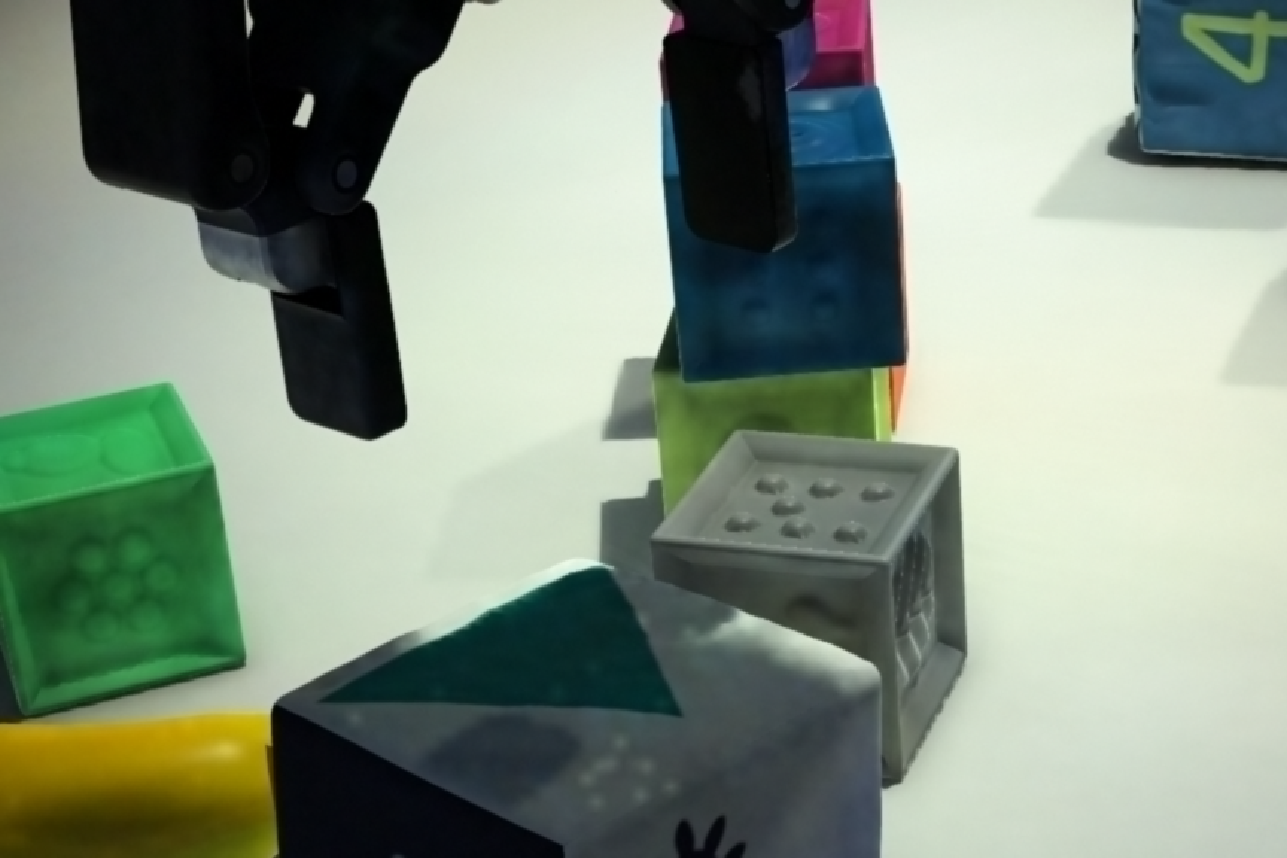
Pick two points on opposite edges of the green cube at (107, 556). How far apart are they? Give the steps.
Physical size: about 7.5 cm
Edge pixels: (75, 400), (135, 689)
Size in pixels = sqrt((135 - 75)^2 + (689 - 400)^2) = 295 px
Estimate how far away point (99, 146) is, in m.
0.401
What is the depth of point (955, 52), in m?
1.068
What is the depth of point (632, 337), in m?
0.839
